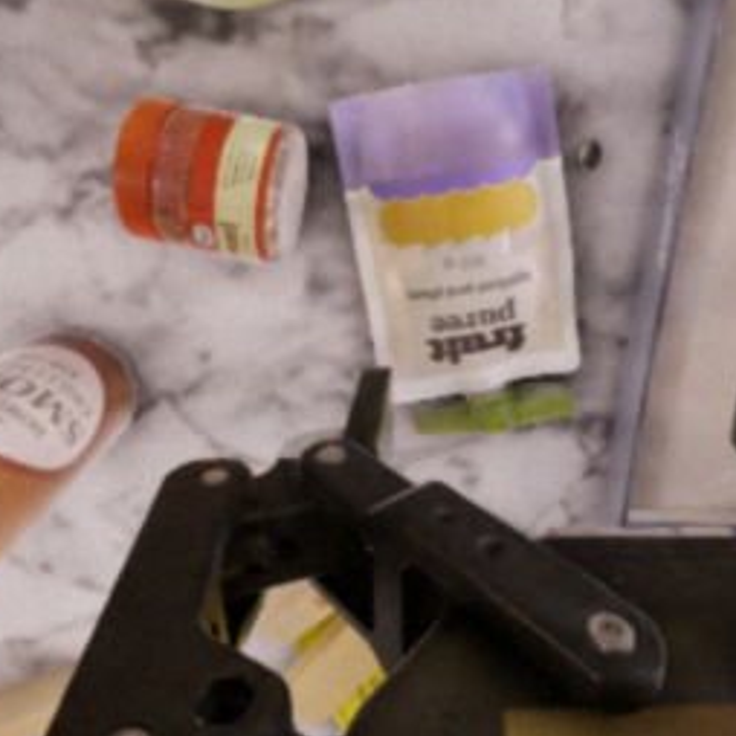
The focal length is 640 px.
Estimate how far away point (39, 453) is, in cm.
19.1
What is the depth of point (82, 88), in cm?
21.7
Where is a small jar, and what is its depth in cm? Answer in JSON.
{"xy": [233, 157], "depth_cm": 18.6}
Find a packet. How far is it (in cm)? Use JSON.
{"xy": [444, 224], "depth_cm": 21.0}
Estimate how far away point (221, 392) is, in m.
0.259
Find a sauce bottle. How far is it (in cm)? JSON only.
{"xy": [65, 404], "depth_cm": 21.0}
